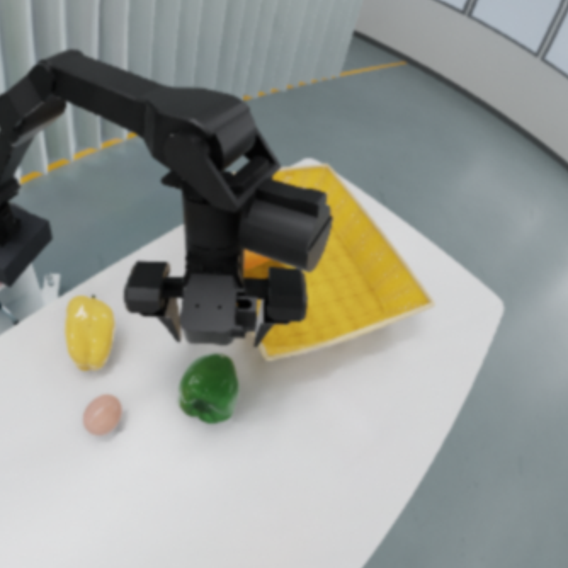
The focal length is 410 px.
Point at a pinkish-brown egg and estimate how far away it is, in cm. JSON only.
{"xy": [102, 424], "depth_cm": 47.1}
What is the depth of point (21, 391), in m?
0.51
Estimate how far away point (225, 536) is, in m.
0.44
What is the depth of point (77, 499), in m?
0.43
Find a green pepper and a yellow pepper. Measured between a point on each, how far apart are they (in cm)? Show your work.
Green pepper: pixel (216, 398), depth ≈ 48.2 cm
Yellow pepper: pixel (87, 352), depth ≈ 51.5 cm
Offset in the image plane ≈ 18.1 cm
Depth offset = 51.5 − 48.2 = 3.3 cm
Straight-line distance = √(offset in the image plane² + depth offset²) = √(18.1² + 3.3²) = 18.4 cm
